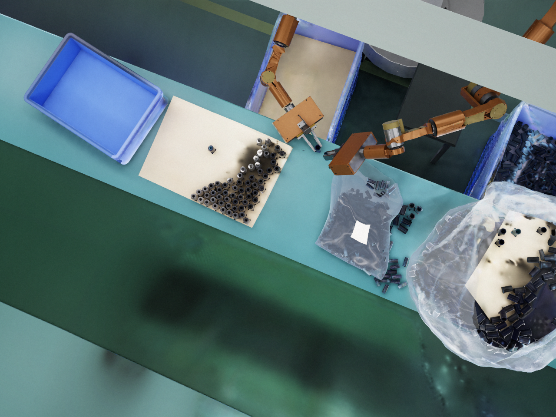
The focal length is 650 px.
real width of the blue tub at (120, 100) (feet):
0.9
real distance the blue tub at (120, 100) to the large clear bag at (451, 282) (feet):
4.2
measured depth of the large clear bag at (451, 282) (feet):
6.7
